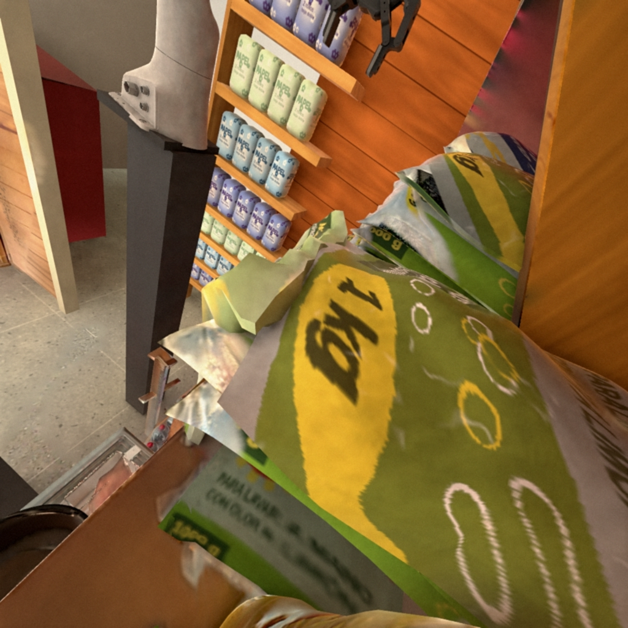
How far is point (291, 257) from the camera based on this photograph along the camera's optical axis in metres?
0.121

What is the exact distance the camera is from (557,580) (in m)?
0.068

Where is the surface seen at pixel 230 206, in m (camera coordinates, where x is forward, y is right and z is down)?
(1.461, -0.497, -0.636)

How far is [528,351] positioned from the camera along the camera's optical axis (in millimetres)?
114

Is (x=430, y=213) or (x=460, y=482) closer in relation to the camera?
(x=460, y=482)

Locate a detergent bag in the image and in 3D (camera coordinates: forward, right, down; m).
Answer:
(241,292), at (0.098, -0.029, -0.009)

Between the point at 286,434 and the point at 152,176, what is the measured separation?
0.771 metres

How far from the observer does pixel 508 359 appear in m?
0.105

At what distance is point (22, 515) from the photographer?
50.6 cm

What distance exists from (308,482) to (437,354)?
0.230ft

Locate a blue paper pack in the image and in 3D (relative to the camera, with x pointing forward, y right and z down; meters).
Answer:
(278,184), at (1.278, -0.187, -0.671)

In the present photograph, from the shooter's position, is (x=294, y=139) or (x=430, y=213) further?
(x=294, y=139)

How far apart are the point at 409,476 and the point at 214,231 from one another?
175.5cm

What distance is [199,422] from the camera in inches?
4.35

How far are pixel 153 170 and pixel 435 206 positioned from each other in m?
0.707

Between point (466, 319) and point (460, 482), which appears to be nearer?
point (460, 482)

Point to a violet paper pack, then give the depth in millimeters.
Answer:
(227,208), 1470 millimeters

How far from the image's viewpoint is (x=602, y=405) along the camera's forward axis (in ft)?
0.420

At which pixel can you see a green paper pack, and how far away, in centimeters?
[240,80], 112.8 centimeters

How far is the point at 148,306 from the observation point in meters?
0.900

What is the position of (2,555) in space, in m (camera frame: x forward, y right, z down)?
(0.538, -0.681, 0.529)
